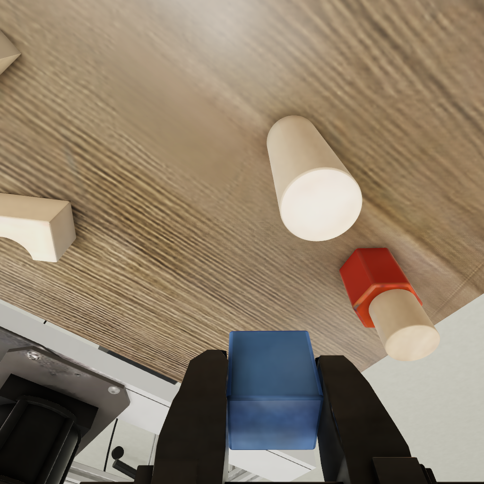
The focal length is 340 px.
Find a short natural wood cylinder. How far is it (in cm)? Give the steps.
Location: (411, 339)
Endpoints: (379, 336), (426, 313)
Size in pixels = √((426 - 379)² + (336 - 313)²) = 52 px
True size ≈ 2.8 cm
Depth = focal length × true size / size in pixels = 340 × 2.8 / 52 = 18.3 cm
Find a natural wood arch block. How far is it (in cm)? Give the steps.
Location: (39, 218)
Endpoints: (32, 259), (40, 197)
Size in pixels = √((40 - 32)² + (259 - 197)²) = 63 px
True size ≈ 3.9 cm
Depth = focal length × true size / size in pixels = 340 × 3.9 / 63 = 21.0 cm
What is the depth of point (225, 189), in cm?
21.5
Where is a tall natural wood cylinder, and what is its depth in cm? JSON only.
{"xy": [322, 211], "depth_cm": 12.3}
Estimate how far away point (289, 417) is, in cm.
10.7
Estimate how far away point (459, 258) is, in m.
0.241
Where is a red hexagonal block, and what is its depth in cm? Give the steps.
Location: (384, 268)
Endpoints: (350, 301), (401, 269)
Size in pixels = √((401 - 350)² + (301 - 269)²) = 60 px
True size ≈ 3.7 cm
Depth = focal length × true size / size in pixels = 340 × 3.7 / 60 = 21.0 cm
